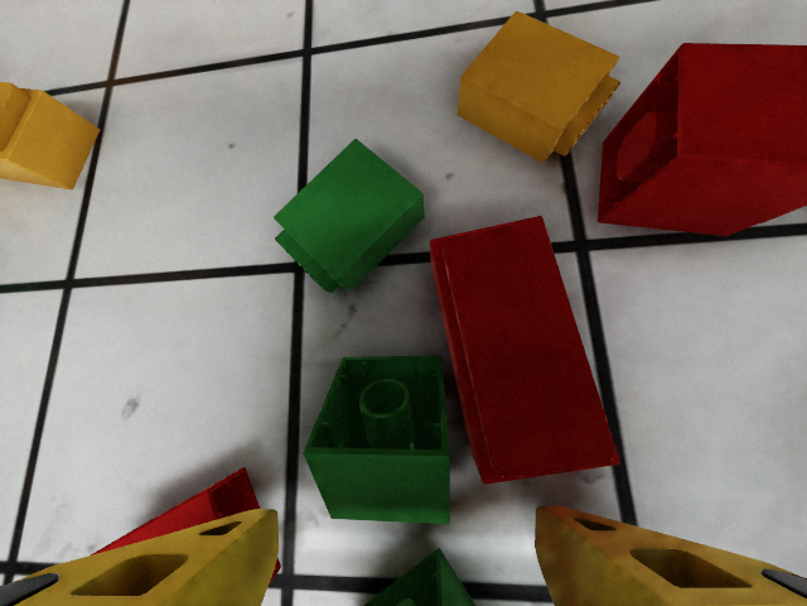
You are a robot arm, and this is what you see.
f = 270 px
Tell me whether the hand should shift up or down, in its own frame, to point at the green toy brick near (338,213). For pointing at the green toy brick near (338,213), the required vertical shift in the tool frame is up.
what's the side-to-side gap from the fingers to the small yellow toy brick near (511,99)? Best guess: 3.4 centimetres right.
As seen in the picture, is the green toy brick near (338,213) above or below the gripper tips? In the picture, the green toy brick near (338,213) is above the gripper tips.
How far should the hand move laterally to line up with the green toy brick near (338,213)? Should be 2.1 centimetres left.
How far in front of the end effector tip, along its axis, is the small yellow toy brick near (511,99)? 2.4 centimetres forward.
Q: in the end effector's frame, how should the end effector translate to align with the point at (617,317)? The move is 6.8 centimetres right and 5.2 centimetres up.
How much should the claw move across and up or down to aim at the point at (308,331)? Approximately 3.4 centimetres left and 4.5 centimetres up.
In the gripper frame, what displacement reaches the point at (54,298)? The hand-frame displacement from the fingertips to the point at (54,298) is 14.3 centimetres left, 5.7 centimetres up and 4.5 centimetres forward.
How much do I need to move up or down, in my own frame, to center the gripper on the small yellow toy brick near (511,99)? That's 12.1 centimetres up, gripper frame.
